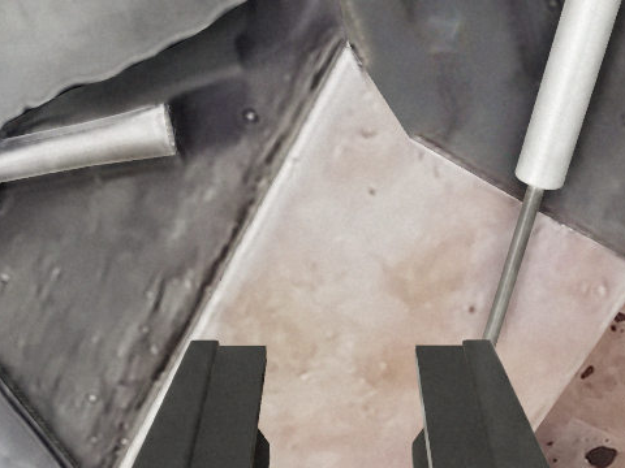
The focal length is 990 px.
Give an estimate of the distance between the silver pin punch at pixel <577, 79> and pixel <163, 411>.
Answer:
0.135 meters.
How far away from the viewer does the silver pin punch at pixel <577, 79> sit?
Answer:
0.227 meters.
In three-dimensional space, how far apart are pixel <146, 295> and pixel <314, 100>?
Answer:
0.070 meters.
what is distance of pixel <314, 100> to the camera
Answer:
0.246 meters.
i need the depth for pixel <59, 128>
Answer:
0.240 meters.
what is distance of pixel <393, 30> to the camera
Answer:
0.235 meters.
